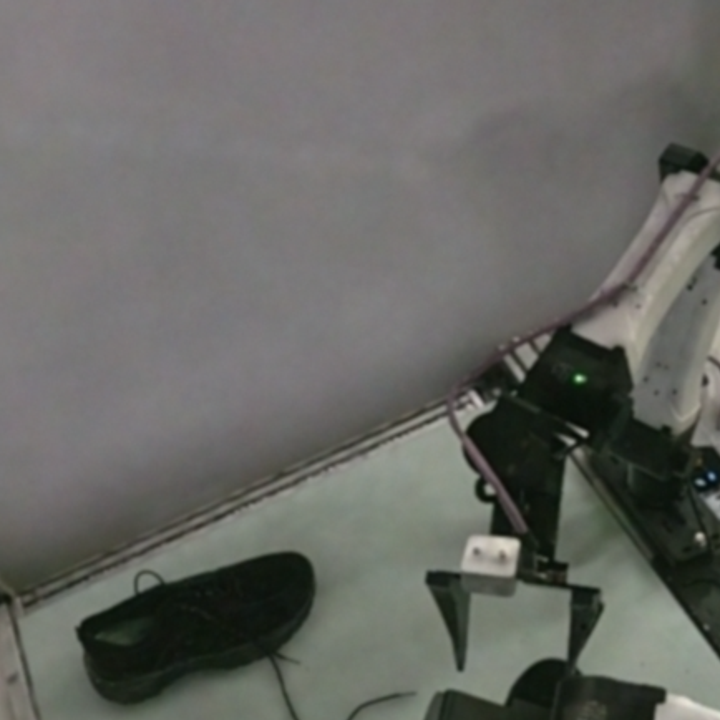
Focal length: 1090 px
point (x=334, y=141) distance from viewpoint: 114.3 cm
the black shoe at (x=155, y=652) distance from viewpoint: 116.7 cm
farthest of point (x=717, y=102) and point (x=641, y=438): Point (x=717, y=102)
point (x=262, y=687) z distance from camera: 120.1 cm
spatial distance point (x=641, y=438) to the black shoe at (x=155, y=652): 57.1 cm
